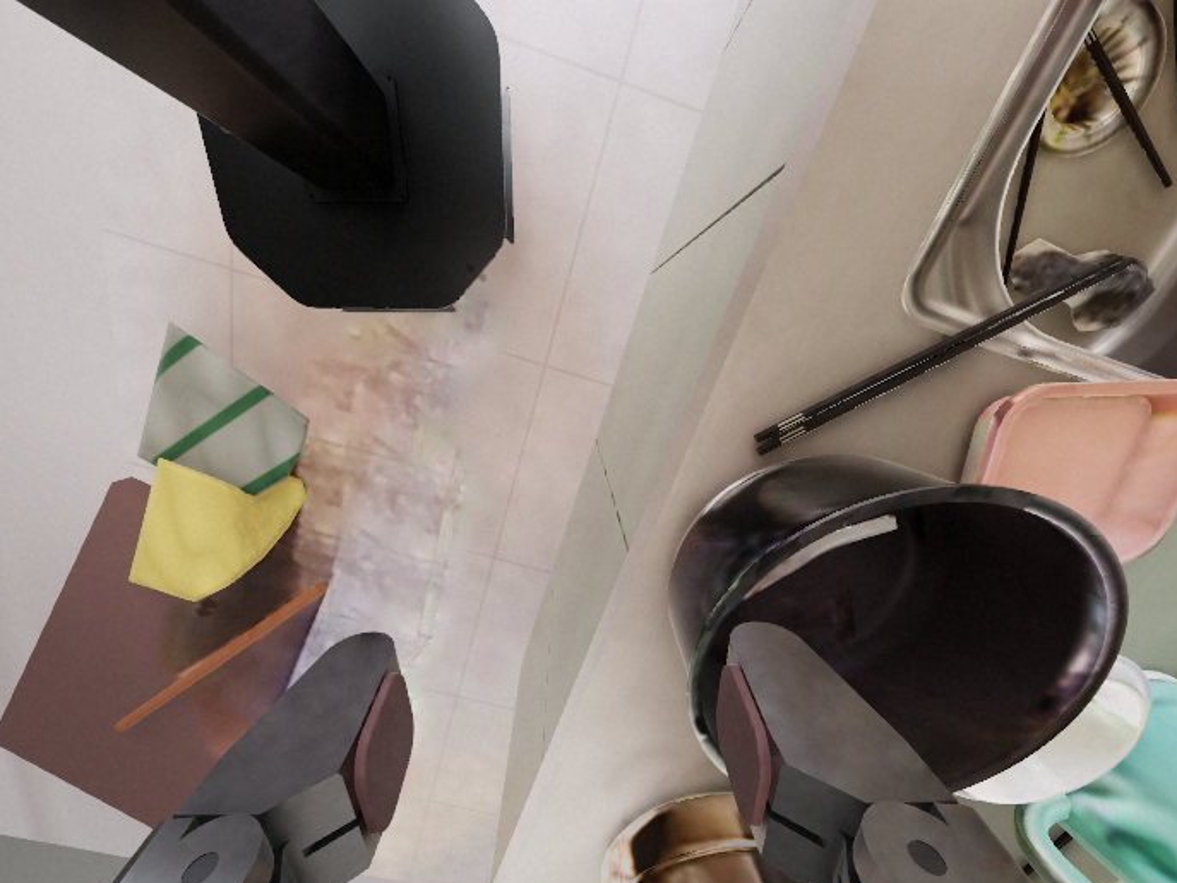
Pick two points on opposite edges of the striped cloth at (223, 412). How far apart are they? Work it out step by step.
True span ≈ 39.9 cm
Opposite edges: (152, 390), (306, 438)
Span in the image = √((306 - 152)² + (438 - 390)²) = 161 px
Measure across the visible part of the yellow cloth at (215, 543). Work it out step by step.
True span ≈ 29.6 cm
Opposite edges: (202, 598), (231, 483)
Span in the image = √((231 - 202)² + (598 - 483)²) = 119 px
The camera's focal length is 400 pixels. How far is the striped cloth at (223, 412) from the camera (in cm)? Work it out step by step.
Depth = focal length × true span / span in the image = 400 × 39.9 / 161 = 99.1 cm
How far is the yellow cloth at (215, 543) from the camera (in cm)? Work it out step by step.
Depth = focal length × true span / span in the image = 400 × 29.6 / 119 = 99.5 cm
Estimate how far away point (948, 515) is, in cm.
29.0
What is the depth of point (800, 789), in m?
0.083
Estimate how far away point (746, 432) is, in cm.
30.1
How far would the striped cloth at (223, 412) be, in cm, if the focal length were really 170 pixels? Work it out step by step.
Depth = focal length × true span / span in the image = 170 × 39.9 / 161 = 42.1 cm
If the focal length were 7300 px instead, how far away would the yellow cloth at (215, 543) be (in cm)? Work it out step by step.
Depth = focal length × true span / span in the image = 7300 × 29.6 / 119 = 1815.8 cm
